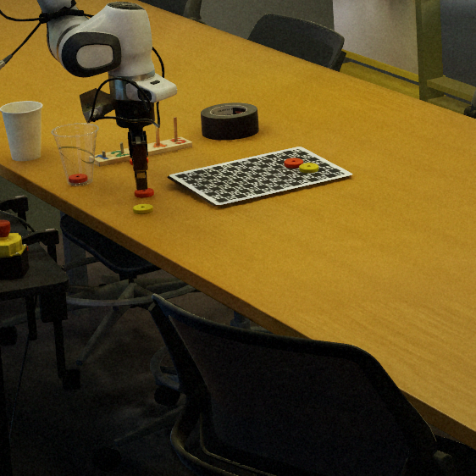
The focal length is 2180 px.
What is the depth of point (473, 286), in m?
3.58
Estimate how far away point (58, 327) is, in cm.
412.2
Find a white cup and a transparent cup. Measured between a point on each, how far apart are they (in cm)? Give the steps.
White cup: pixel (14, 116), depth: about 443.9 cm
Transparent cup: pixel (76, 163), depth: about 425.8 cm
Gap in the image plane: about 16.8 cm
Depth gap = 443.9 - 425.8 = 18.1 cm
Straight-line distance = sqrt(gap in the image plane^2 + depth gap^2) = sqrt(16.8^2 + 18.1^2) = 24.7 cm
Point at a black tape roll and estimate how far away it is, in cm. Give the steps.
Location: (224, 118)
Edges: (200, 123), (258, 119)
Apparent size = sqrt((258 - 200)^2 + (123 - 119)^2) = 58 px
Physical size: about 12.0 cm
Depth = focal length * physical size / apparent size = 2180 * 12.0 / 58 = 451.0 cm
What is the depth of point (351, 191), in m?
4.12
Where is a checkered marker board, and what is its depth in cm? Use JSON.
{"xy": [213, 182], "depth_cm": 418.5}
